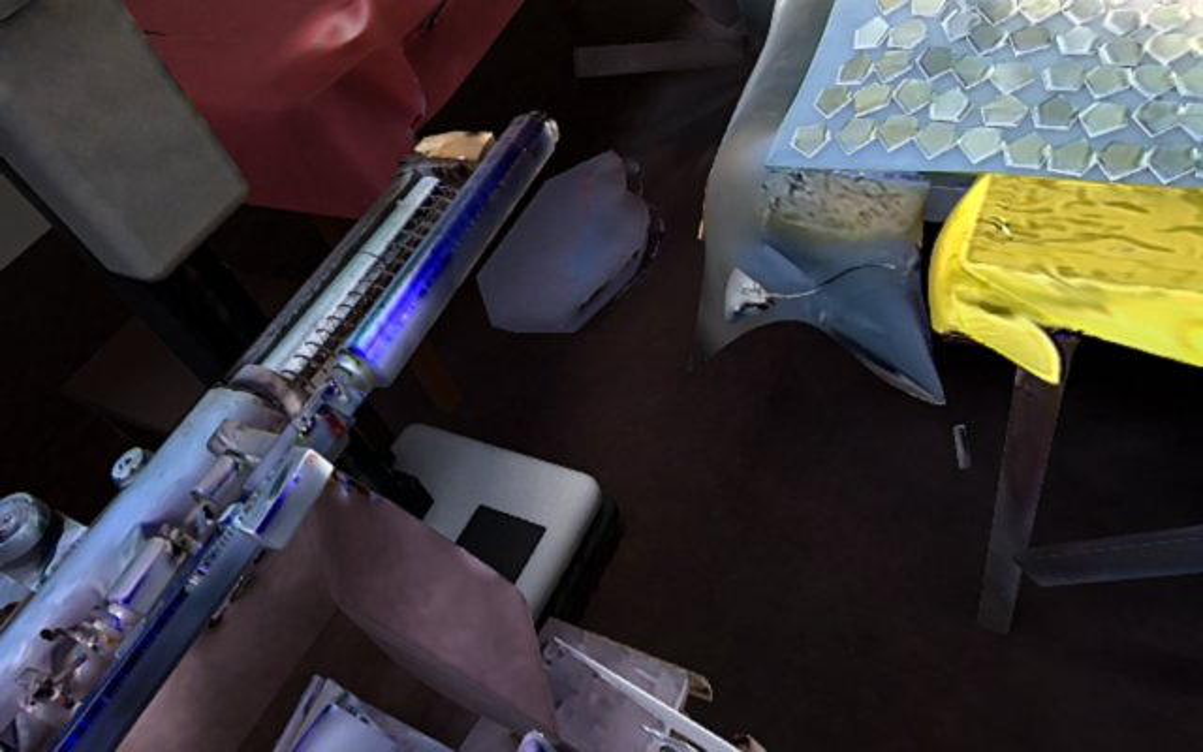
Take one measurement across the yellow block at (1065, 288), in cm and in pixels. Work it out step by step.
True span ≈ 19.1 cm
Edge pixels: (1065, 180), (1065, 379)
Apparent span = 379 − 180 = 199 px
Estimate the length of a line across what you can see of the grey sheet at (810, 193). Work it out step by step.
True span ≈ 25.7 cm
Edge pixels: (708, 183), (924, 206)
Apparent span = √((924 − 708)² + (206 − 183)²) = 217 px
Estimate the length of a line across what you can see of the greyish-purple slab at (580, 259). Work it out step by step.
True span ≈ 33.4 cm
Edge pixels: (520, 214), (620, 289)
Apparent span = √((620 − 520)² + (289 − 214)²) = 125 px
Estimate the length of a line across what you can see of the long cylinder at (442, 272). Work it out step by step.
True span ≈ 3.7 cm
Edge pixels: (415, 252), (460, 285)
Apparent span = √((460 − 415)² + (285 − 252)²) = 56 px
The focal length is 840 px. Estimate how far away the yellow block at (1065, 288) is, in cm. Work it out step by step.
Distance from the camera = focal length × true span / apparent span = 840 × 19.1 / 199 = 80.6 cm
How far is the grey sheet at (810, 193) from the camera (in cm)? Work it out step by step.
Distance from the camera = focal length × true span / apparent span = 840 × 25.7 / 217 = 99.5 cm
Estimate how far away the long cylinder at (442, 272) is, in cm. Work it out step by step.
Distance from the camera = focal length × true span / apparent span = 840 × 3.7 / 56 = 55.5 cm
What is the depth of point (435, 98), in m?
1.37
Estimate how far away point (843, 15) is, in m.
1.06
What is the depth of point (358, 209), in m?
1.31
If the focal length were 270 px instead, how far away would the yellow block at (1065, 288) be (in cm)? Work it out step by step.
Distance from the camera = focal length × true span / apparent span = 270 × 19.1 / 199 = 25.9 cm
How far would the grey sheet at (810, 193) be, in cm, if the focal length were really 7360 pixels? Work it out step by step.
Distance from the camera = focal length × true span / apparent span = 7360 × 25.7 / 217 = 871.7 cm
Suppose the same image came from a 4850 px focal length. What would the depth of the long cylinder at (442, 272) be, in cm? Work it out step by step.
Distance from the camera = focal length × true span / apparent span = 4850 × 3.7 / 56 = 320.4 cm
